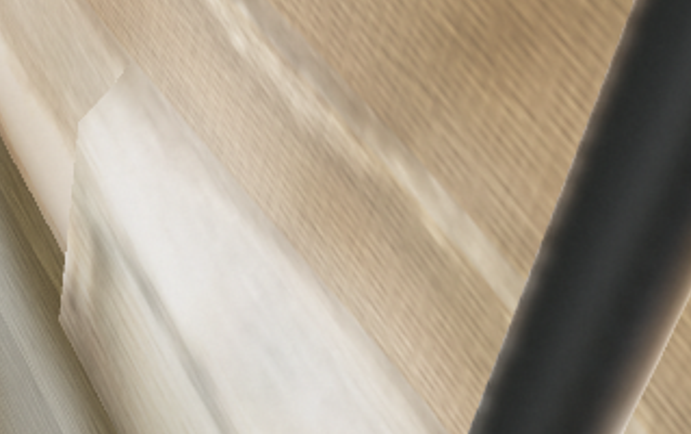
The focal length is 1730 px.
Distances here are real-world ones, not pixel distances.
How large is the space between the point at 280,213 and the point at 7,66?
184 mm

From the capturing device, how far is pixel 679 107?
0.208 m

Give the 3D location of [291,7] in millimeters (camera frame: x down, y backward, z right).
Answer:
(-46, -382, -12)

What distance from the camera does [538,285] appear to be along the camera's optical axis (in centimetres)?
24.0

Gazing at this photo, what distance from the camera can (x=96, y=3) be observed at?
48.5cm

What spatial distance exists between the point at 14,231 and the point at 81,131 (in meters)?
0.146

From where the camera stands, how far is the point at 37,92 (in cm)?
54.9

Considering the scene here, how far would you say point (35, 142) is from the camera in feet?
1.791

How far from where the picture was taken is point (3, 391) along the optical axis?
686 mm

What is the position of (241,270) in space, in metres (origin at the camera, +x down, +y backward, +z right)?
(0.013, -0.431, -0.026)

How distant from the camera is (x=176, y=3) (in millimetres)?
436

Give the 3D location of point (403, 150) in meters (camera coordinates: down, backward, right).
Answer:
(-0.014, -0.354, 0.012)

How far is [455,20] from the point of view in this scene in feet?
1.069

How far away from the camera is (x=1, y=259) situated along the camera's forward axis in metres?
0.638
